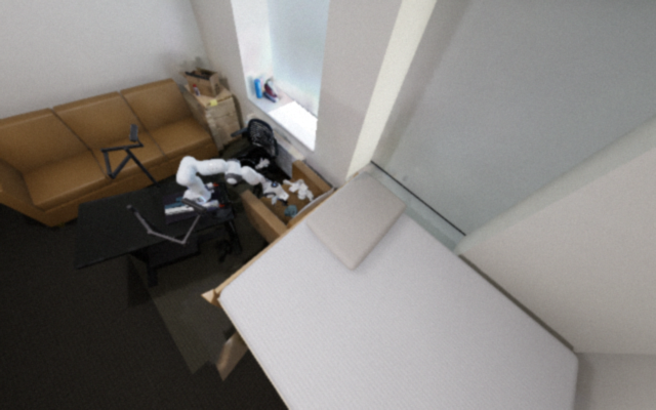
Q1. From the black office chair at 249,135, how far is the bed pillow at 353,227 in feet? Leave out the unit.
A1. 6.3

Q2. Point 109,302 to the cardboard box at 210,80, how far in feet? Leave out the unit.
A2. 8.6

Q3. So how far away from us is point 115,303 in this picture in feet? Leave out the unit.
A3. 6.7

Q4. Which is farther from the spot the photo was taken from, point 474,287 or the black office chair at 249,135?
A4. black office chair at 249,135

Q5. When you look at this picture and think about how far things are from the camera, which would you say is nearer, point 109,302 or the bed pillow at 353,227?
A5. bed pillow at 353,227

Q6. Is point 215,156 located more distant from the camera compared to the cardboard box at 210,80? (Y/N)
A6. Y

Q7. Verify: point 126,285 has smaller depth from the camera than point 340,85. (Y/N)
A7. N

